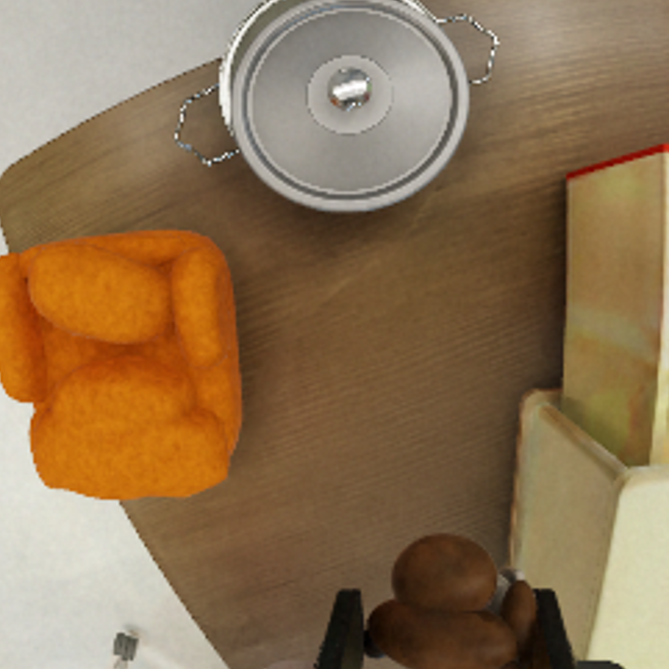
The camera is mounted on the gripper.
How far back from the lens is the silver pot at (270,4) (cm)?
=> about 20.5 cm
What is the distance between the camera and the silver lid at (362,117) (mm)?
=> about 208 mm
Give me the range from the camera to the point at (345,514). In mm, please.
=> about 279 mm
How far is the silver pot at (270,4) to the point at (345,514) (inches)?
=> about 9.9 in
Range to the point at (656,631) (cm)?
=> about 17.0 cm
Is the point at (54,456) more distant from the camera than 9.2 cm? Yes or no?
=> yes
